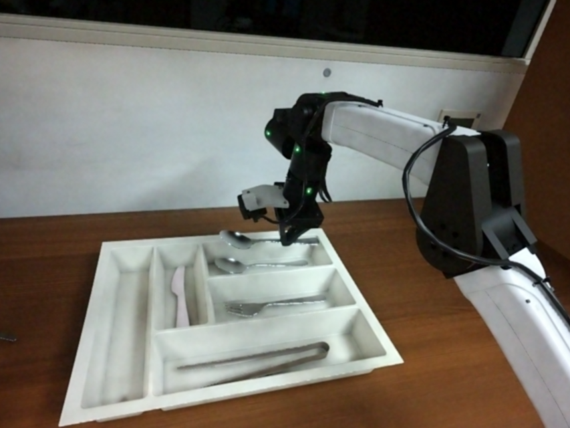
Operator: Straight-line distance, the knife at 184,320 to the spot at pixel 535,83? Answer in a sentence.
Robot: The 3D distance between the knife at 184,320 and the spot at pixel 535,83 comes to 1004 mm.
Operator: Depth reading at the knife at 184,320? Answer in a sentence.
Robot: Looking through the camera, the knife at 184,320 is about 568 mm away.
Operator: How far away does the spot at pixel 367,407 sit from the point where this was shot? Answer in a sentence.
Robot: From where the picture was taken, the spot at pixel 367,407 is about 499 mm away.
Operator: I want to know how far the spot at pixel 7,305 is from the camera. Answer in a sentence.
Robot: The range from the camera to the spot at pixel 7,305 is 562 mm.
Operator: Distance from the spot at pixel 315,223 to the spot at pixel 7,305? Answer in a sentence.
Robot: The Euclidean distance from the spot at pixel 7,305 to the spot at pixel 315,223 measures 515 mm.
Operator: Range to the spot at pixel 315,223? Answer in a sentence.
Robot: From the lens, the spot at pixel 315,223 is about 574 mm away.
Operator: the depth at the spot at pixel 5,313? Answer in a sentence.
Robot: The spot at pixel 5,313 has a depth from the camera of 550 mm.
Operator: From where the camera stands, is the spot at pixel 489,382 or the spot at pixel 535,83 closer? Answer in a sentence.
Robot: The spot at pixel 489,382 and the spot at pixel 535,83 differ in depth, and the closer of them is the spot at pixel 489,382.
